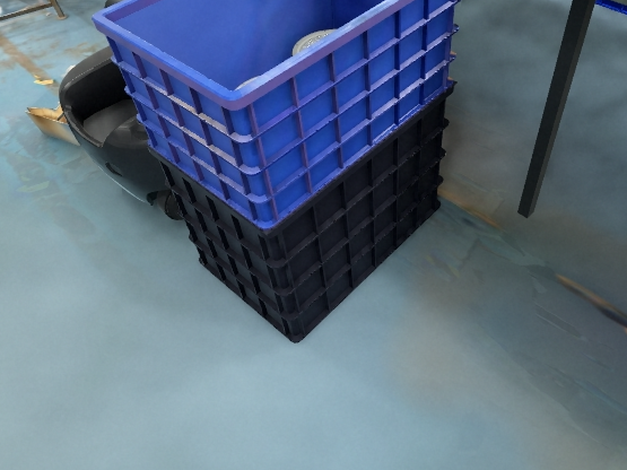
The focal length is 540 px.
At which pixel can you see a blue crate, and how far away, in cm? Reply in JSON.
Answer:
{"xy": [355, 103], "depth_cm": 105.2}

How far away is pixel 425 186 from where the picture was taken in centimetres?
153.2

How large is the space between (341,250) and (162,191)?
24.00 inches

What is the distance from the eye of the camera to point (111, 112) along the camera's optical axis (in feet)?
5.68

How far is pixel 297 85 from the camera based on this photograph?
0.93m

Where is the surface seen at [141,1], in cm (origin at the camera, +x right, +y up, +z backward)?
(-33.5, 45.7, -107.1)

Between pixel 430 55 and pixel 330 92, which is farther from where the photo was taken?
pixel 430 55

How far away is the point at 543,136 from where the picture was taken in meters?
1.36

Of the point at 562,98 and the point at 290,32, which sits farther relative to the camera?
the point at 290,32

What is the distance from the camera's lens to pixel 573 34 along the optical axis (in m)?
1.13

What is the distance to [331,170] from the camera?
1136mm

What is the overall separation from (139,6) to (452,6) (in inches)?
25.23

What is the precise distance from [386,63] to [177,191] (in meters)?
0.59

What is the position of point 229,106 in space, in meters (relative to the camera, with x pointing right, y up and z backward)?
(-0.127, 0.197, -0.836)

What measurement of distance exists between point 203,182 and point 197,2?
0.38m

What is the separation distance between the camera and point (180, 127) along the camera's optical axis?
3.454 ft

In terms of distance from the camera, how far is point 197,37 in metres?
1.20

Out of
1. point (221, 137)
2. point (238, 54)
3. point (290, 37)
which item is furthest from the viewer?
point (290, 37)
